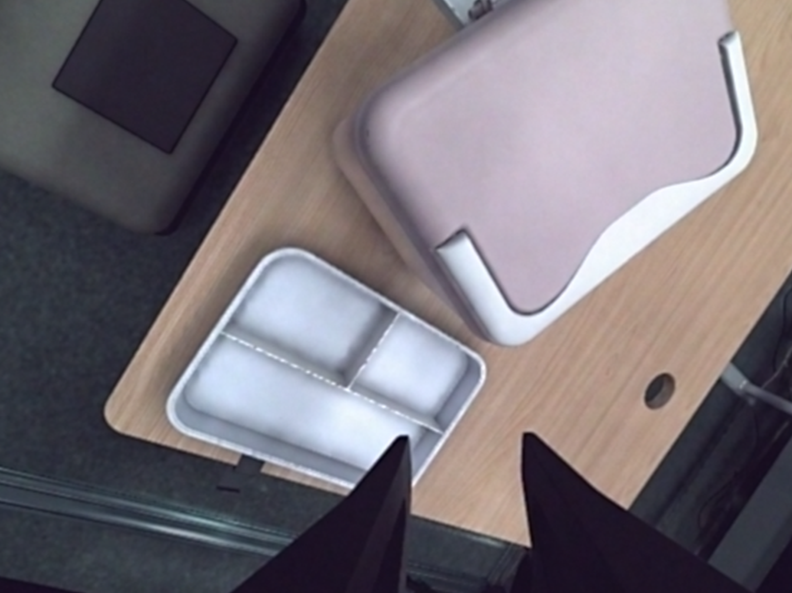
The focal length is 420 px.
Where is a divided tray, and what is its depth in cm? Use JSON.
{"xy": [329, 363], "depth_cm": 35.3}
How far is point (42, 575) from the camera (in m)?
0.91
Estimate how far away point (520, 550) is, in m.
1.44
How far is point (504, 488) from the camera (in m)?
0.48
